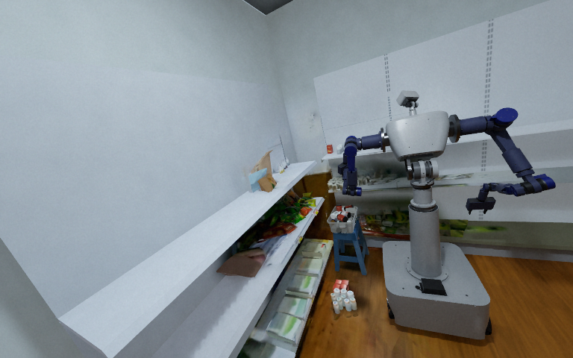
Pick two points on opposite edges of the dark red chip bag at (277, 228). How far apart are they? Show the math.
Real size ~ 27.9 cm
Opposite edges: (263, 232), (296, 225)
Apparent size = sqrt((296 - 263)**2 + (232 - 225)**2) = 34 px
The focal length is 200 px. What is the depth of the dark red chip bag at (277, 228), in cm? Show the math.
Depth = focal length * real size / apparent size = 200 * 27.9 / 34 = 164.1 cm
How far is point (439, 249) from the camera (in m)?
1.31
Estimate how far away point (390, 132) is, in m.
1.28
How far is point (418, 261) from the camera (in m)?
1.37
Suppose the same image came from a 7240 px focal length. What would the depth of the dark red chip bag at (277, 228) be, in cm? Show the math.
Depth = focal length * real size / apparent size = 7240 * 27.9 / 34 = 5941.1 cm
